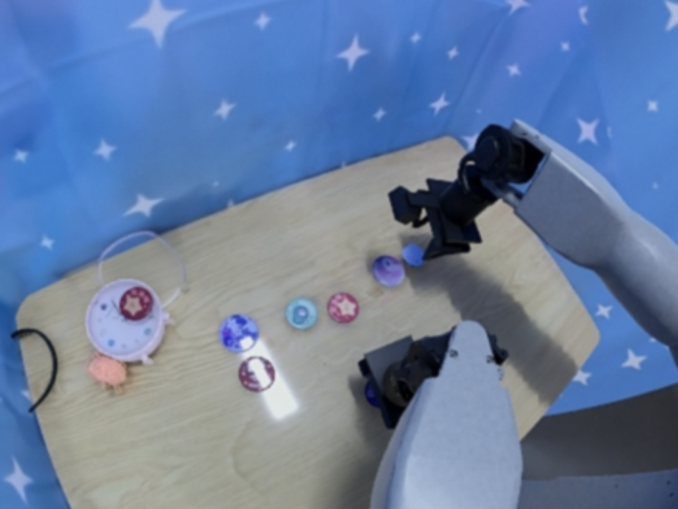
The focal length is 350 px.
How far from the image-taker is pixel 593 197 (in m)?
0.300

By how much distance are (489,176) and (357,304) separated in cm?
27.8

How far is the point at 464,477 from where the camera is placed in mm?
180

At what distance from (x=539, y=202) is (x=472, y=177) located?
0.336ft

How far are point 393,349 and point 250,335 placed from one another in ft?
0.680

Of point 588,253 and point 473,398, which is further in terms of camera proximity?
point 588,253

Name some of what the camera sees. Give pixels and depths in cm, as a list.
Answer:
- pale pink clock (107, 318): 42.5 cm
- peach hair tie (109, 373): 39.0 cm

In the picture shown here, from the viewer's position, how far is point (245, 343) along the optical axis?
480mm

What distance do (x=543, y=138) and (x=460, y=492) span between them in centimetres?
35.8

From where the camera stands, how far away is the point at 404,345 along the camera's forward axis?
416 mm

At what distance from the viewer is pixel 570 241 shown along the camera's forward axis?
336 millimetres

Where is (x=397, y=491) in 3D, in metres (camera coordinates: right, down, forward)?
(0.039, 0.141, 0.177)

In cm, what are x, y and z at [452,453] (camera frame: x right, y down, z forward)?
(7.5, 12.5, 19.2)

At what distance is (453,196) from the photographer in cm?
44.7

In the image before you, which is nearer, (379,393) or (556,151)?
(556,151)

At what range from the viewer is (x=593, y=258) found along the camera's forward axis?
1.069 ft

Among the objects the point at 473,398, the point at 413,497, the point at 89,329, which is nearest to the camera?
the point at 413,497

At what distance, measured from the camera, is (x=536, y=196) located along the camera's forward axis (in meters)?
0.351
